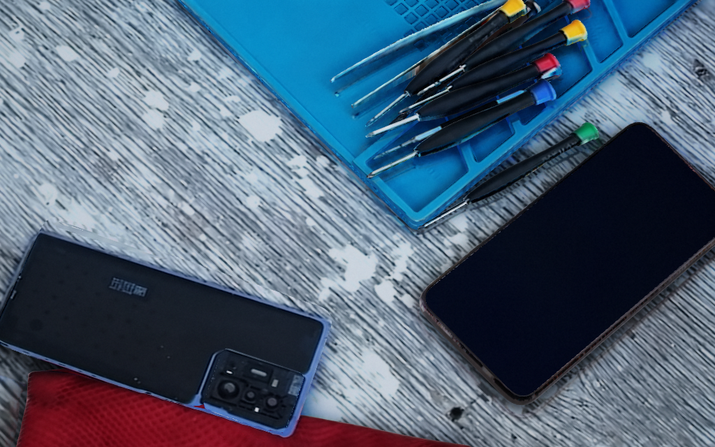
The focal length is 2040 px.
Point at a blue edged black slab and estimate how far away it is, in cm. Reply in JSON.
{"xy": [83, 315], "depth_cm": 104.5}
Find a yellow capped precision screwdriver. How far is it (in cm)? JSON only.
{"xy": [516, 6], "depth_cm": 113.7}
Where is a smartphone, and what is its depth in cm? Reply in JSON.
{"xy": [590, 237], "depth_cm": 108.6}
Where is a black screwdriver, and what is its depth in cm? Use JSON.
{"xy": [475, 195], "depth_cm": 109.5}
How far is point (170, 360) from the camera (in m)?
1.037
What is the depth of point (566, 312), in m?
1.065
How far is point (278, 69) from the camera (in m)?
1.124
